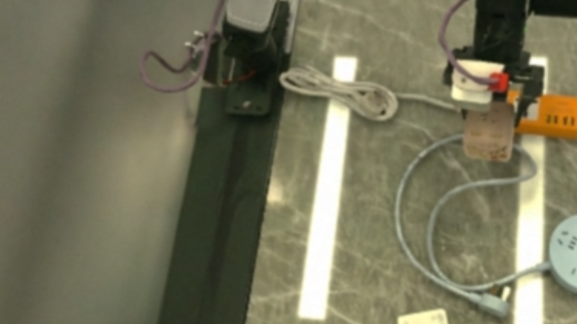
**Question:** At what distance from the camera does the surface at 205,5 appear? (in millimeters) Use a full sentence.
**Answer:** The distance from the camera to the surface at 205,5 is 1184 mm.

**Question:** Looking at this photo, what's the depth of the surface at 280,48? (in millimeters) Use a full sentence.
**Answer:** From the viewpoint of this photo, the surface at 280,48 is 1106 mm away.

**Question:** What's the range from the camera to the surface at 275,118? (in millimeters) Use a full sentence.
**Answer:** From where the picture was taken, the surface at 275,118 is about 1082 mm away.

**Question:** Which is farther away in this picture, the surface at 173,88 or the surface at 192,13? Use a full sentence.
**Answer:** Comparing the surface at 192,13 and the surface at 173,88, the more distant object is the surface at 192,13.

